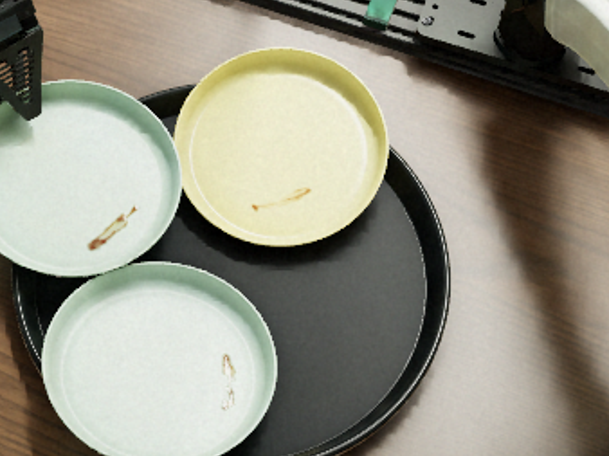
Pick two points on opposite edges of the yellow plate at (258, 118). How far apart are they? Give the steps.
Physical span ~ 18.2 cm
Opposite edges: (262, 48), (302, 244)
Span in the image = sqrt((302 - 262)**2 + (244 - 48)**2) = 200 px
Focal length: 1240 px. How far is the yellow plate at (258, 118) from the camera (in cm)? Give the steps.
Depth = focal length * physical span / span in the image = 1240 * 18.2 / 200 = 112.8 cm
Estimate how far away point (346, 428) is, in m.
0.983
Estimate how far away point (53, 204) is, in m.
1.047
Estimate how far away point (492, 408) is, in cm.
99.5
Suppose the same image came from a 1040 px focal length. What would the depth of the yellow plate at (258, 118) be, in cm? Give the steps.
Depth = focal length * physical span / span in the image = 1040 * 18.2 / 200 = 94.6 cm
